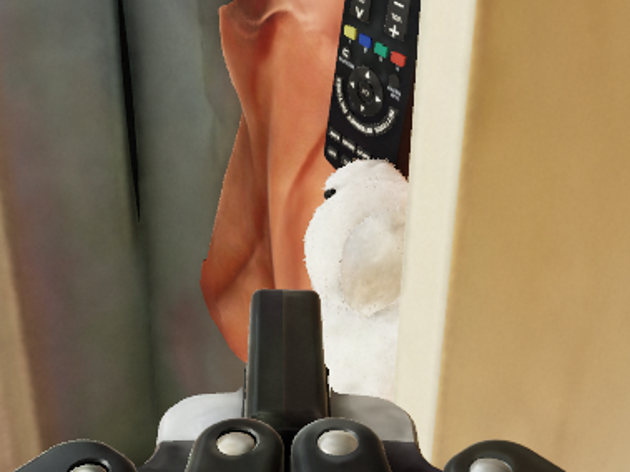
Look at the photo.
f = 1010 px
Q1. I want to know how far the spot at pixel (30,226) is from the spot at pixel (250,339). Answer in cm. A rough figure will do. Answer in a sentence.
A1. As the crow flies, the spot at pixel (30,226) to the spot at pixel (250,339) is 56 centimetres.

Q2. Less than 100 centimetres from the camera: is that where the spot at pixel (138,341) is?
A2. Yes.

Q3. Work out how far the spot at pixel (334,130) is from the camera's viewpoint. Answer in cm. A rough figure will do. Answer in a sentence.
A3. The estimated depth of the spot at pixel (334,130) from the camera is 50 centimetres.

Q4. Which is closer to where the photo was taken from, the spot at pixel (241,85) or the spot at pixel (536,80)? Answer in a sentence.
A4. For the spot at pixel (241,85) versus the spot at pixel (536,80), closer to the camera is the spot at pixel (536,80).

